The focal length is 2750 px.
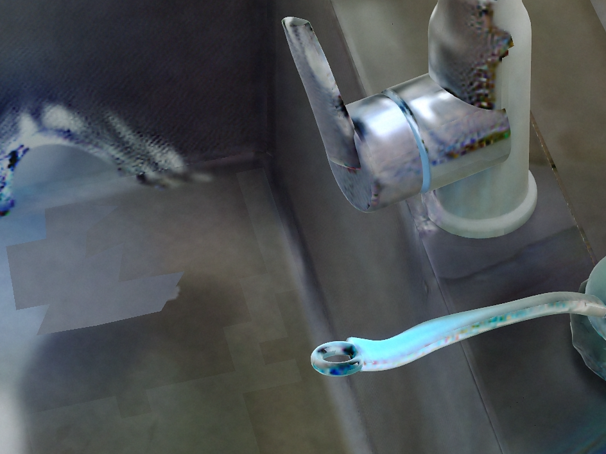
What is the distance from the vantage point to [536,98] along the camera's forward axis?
1.276 metres

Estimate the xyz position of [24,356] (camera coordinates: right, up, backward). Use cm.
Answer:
(-14.7, -6.9, -145.3)

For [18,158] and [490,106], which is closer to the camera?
[490,106]

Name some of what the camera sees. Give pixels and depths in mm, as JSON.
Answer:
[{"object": "silver main tap", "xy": [486, 158], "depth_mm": 1169}, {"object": "silver tap handle", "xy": [377, 138], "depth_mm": 1142}]

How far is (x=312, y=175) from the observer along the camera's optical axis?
144.2 centimetres

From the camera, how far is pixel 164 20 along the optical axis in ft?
4.833

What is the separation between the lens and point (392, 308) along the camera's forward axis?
1295 mm

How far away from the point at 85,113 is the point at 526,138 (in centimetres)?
38.0

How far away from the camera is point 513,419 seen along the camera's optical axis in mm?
1139

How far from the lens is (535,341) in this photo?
1.168m

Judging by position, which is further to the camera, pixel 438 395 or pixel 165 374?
pixel 165 374

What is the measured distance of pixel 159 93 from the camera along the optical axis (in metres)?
1.506

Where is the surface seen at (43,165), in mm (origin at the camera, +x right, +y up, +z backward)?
(-143, 34, -1521)

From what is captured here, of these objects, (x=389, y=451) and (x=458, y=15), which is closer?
(x=458, y=15)

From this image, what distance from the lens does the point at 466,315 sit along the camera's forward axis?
108.0 cm

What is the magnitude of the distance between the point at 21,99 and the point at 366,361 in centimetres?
49.2

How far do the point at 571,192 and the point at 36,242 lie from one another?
0.387 m

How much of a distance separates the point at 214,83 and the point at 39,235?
128 mm
